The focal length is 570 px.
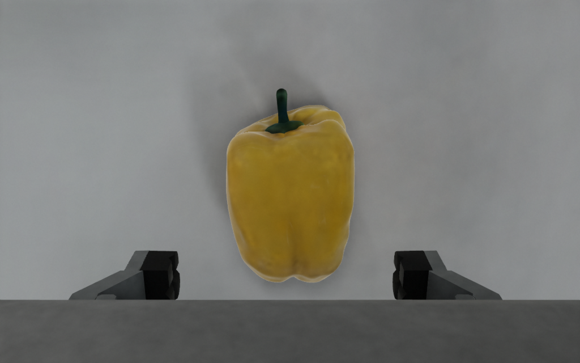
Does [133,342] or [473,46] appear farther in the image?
[473,46]

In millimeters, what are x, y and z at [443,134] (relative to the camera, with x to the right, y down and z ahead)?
(90, -27, 334)

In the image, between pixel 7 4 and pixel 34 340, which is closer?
pixel 34 340

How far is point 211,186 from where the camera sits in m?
0.34

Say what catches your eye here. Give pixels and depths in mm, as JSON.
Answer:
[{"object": "yellow bell pepper", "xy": [301, 172], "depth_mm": 271}]

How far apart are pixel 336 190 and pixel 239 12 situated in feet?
0.40

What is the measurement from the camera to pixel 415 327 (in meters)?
0.14

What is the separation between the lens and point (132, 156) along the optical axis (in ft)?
1.10

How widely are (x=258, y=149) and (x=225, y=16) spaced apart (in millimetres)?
95

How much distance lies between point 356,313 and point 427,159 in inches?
8.05

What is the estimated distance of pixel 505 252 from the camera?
0.35 meters

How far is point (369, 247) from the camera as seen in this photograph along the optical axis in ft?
1.14

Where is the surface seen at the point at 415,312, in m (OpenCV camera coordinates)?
(0.033, 0.034, 0.149)

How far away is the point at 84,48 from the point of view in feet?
1.07

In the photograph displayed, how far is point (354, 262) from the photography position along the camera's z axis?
0.35 meters

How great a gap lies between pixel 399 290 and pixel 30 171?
24.1cm

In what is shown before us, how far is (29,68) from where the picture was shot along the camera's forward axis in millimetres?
327

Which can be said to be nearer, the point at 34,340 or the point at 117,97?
the point at 34,340
